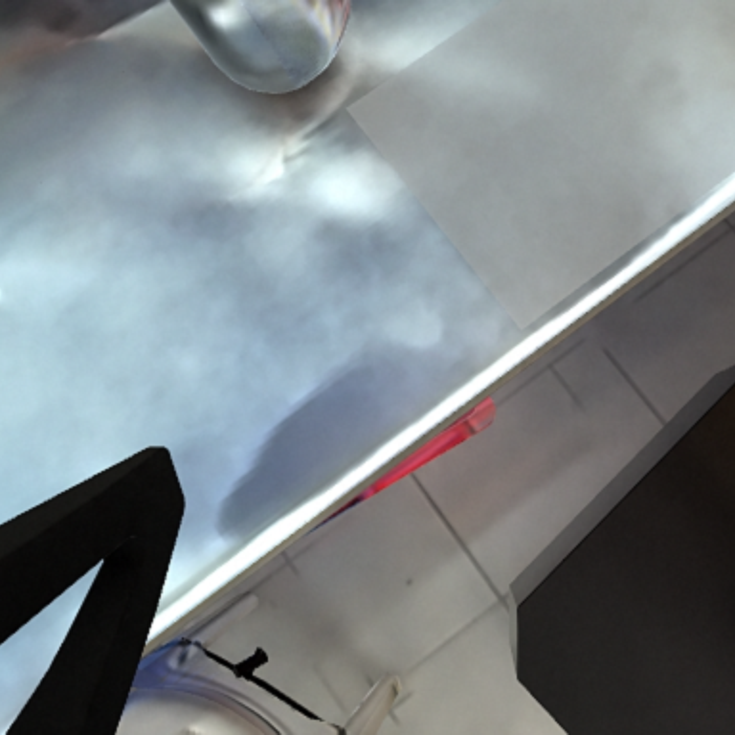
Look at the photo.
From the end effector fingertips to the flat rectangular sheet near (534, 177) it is 23.6 cm.
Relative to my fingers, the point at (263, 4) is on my left.
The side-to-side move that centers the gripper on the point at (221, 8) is 10.5 cm left.
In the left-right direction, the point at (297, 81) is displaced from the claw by 8.7 cm left.
